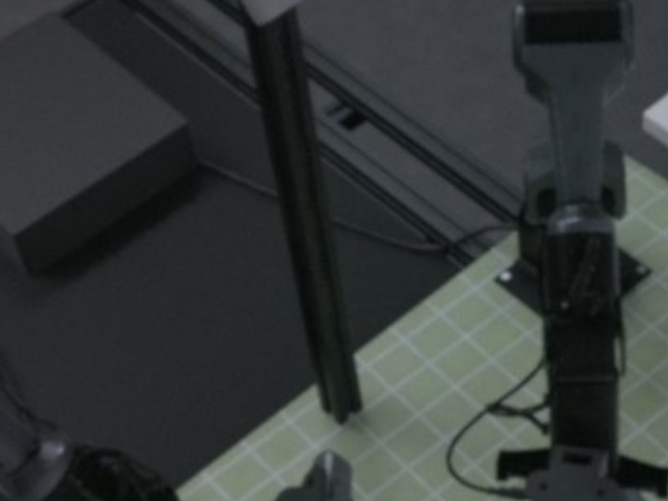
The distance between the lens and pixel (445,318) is 6 feet.
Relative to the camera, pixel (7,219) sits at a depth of 6 feet.
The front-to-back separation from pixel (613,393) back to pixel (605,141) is 1 foot.
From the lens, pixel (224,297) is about 6 feet away.
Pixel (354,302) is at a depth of 6 feet.
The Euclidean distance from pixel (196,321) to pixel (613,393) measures 2 feet.
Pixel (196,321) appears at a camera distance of 6 feet.
